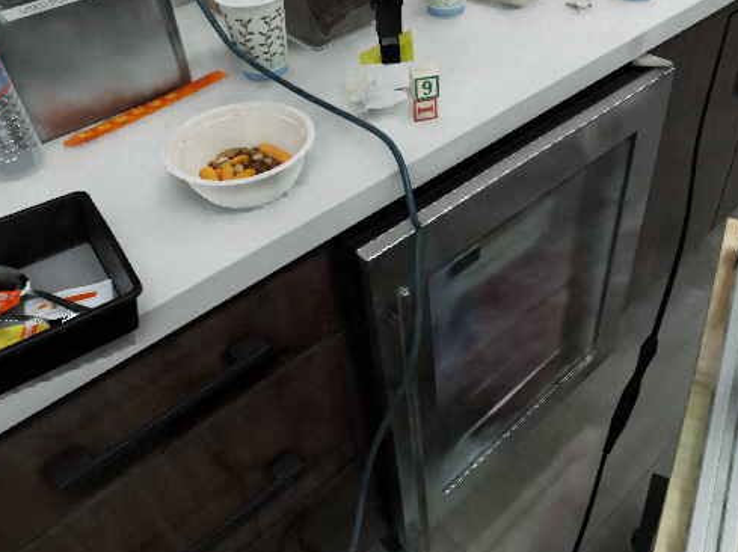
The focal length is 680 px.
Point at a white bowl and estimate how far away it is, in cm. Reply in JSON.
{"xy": [245, 128], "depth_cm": 76.8}
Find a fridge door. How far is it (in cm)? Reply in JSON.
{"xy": [485, 322], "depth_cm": 99.5}
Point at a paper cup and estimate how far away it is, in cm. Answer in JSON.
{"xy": [260, 29], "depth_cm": 85.5}
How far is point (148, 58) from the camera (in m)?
0.848
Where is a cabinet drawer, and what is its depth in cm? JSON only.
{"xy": [212, 477], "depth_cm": 77.7}
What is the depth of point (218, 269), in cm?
63.8
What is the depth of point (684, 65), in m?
1.181
